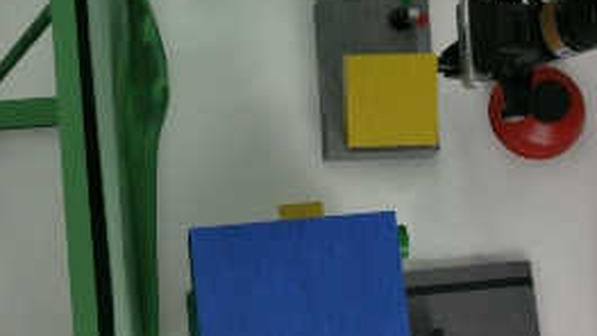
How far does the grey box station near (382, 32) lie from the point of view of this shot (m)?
1.33
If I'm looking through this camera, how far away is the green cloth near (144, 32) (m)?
1.34
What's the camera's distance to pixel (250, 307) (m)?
1.06
